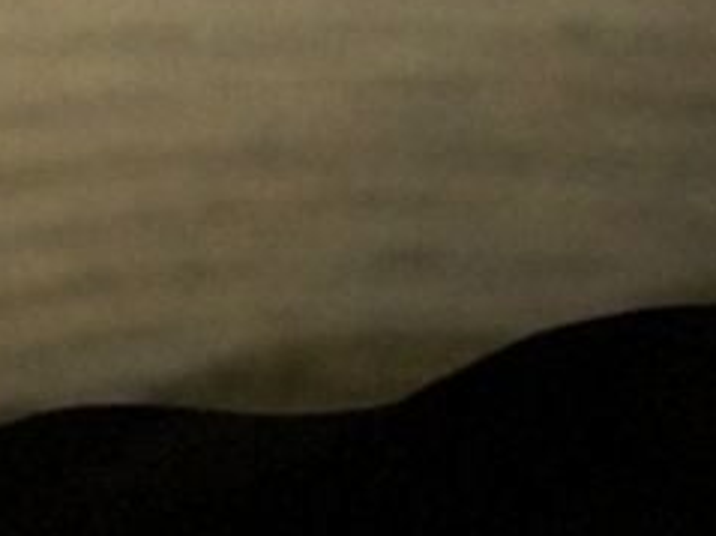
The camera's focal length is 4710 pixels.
Find the depth of the surface at (699, 172).
80.2 centimeters.

How far away from the viewer does the surface at (76, 97) sit?
The camera is 80.9 centimeters from the surface at (76, 97).

what's the real distance the surface at (519, 262) to the surface at (358, 393)
It's about 3.9 centimeters.

How far off is the surface at (591, 360) from the surface at (699, 172)?
They're about 13.0 centimeters apart.

The surface at (591, 360) and the surface at (358, 393): which one is nearer to the camera?
The surface at (591, 360).

Estimate the camera's range to the surface at (429, 58).
Looks like 80.8 centimeters.

distance camera the surface at (519, 262)
Roughly 82.0 centimeters.

